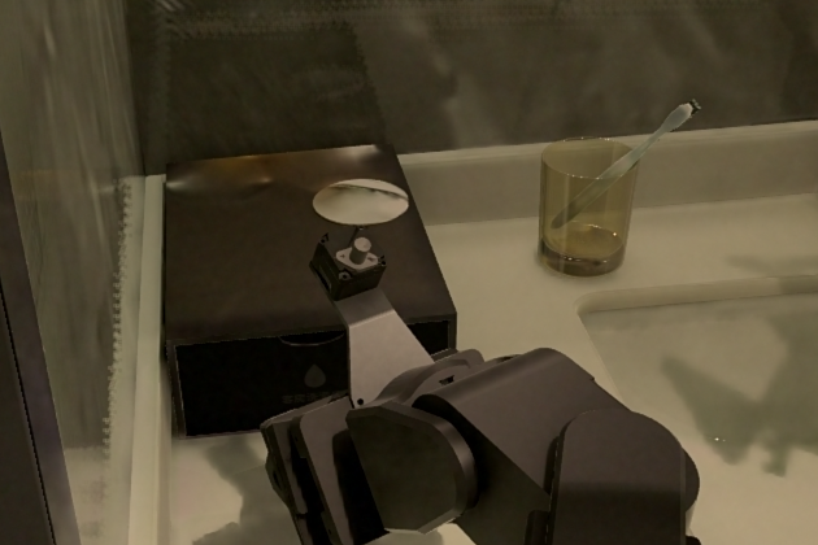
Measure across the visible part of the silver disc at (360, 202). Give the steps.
Physical size ≈ 6.9 cm
Endpoints: (312, 202), (408, 202)
Apparent size = 408 − 312 = 96 px
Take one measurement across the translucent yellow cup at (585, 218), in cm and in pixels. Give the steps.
Physical size ≈ 11.0 cm
Endpoints: (581, 278), (592, 137)
Apparent size = √((592 − 581)² + (278 − 137)²) = 141 px
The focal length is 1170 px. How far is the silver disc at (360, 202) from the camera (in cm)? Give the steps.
Depth = focal length × physical size / apparent size = 1170 × 6.9 / 96 = 84.1 cm
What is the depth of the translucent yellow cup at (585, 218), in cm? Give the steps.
Depth = focal length × physical size / apparent size = 1170 × 11.0 / 141 = 91.3 cm
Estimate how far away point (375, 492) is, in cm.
50.6
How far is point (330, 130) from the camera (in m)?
0.938
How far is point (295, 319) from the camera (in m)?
0.723
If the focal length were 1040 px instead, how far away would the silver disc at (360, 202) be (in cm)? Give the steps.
Depth = focal length × physical size / apparent size = 1040 × 6.9 / 96 = 74.8 cm
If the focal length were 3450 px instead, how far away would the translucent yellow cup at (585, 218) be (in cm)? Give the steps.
Depth = focal length × physical size / apparent size = 3450 × 11.0 / 141 = 269.1 cm
